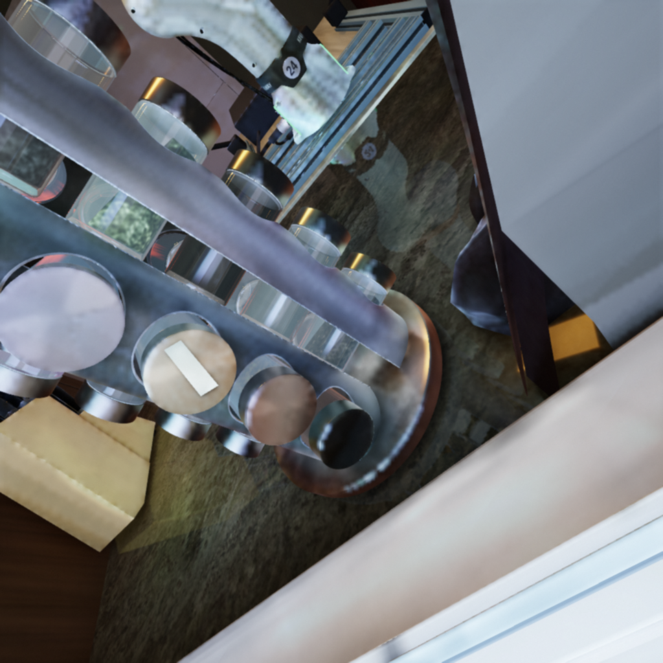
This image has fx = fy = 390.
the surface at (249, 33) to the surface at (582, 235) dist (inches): 30.0
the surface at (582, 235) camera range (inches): 5.2
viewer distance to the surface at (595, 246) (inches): 5.3
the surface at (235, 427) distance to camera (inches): 9.6
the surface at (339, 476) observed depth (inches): 11.8
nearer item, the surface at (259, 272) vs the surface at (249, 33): surface at (259, 272)
